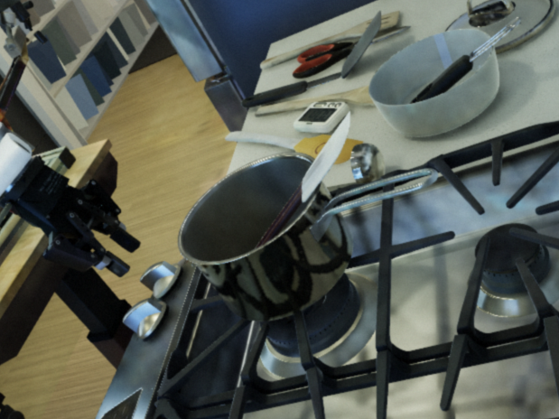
<question>Is the red handled kitchen scissors @ (330, 56) nearer to the camera than the range knob @ (162, 283), or the other way round?
A: the red handled kitchen scissors
B: the range knob</question>
<answer>B</answer>
<question>Is the spot at pixel (299, 194) nearer to the camera than the steel saucepan @ (246, 209), or the other way round?
A: the steel saucepan @ (246, 209)
B: the spot at pixel (299, 194)</question>
<answer>B</answer>
<question>Is the spot at pixel (44, 244) nearer to the camera than the spot at pixel (414, 123), or the other way round?
A: the spot at pixel (414, 123)
B: the spot at pixel (44, 244)</question>
<answer>A</answer>
<question>Is the spot at pixel (51, 259) nearer to the camera than the spot at pixel (312, 384), or the other way round?
A: the spot at pixel (312, 384)
B: the spot at pixel (51, 259)</question>
<answer>A</answer>
<question>Judging from the image, how far is the red handled kitchen scissors @ (330, 56) from the range knob @ (162, 283)?
A: 0.13 metres
B: 0.56 metres
C: 0.27 metres</question>
<answer>B</answer>
<question>what depth is the spot at pixel (494, 157) at
A: 0.09 metres
B: 0.77 metres
C: 0.18 metres
D: 0.37 metres</question>
<answer>B</answer>
<question>Could you work out the distance between the spot at pixel (299, 194) and the steel saucepan @ (246, 209)?
A: 0.13 metres
B: 0.06 metres</question>
<answer>A</answer>
